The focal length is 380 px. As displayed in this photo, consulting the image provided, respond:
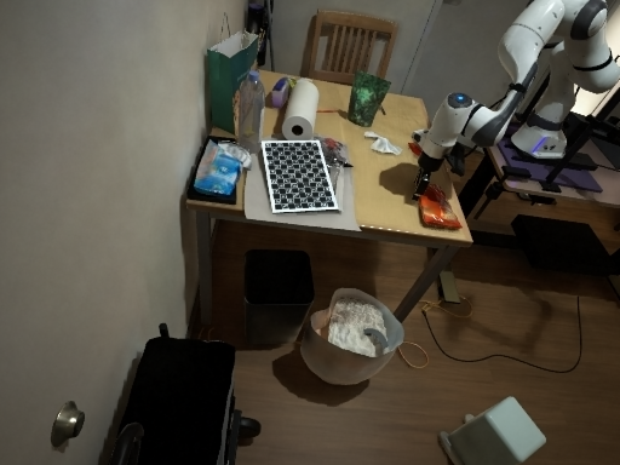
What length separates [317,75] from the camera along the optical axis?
2273mm

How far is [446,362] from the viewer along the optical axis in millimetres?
1710

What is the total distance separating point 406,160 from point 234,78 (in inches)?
26.68

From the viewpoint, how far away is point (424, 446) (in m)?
1.456

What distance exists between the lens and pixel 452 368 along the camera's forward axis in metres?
1.695

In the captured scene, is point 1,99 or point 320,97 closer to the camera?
point 1,99

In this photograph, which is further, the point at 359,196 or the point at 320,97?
the point at 320,97

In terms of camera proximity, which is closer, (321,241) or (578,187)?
(578,187)

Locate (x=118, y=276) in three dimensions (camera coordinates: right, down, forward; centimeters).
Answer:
(-35.9, 8.3, 70.6)

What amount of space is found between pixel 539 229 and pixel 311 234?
135.6cm

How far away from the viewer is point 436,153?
112.8 centimetres

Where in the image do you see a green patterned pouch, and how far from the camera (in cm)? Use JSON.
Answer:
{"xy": [367, 93], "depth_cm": 143.9}

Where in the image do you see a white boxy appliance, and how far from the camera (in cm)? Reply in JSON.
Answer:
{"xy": [498, 436], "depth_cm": 121.5}

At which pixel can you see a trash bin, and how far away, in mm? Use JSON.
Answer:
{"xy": [355, 344], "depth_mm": 1326}

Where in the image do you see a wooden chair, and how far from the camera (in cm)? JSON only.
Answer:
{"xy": [342, 24], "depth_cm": 210.8}

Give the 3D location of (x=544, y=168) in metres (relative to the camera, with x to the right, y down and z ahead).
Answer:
(0.948, -0.257, 1.525)

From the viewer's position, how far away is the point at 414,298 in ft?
4.730

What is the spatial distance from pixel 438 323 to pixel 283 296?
0.772 m

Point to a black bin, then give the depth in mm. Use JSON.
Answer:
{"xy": [288, 273], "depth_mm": 1628}

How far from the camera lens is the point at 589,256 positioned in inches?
84.58

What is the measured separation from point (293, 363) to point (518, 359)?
3.543 ft

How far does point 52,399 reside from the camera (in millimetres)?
525
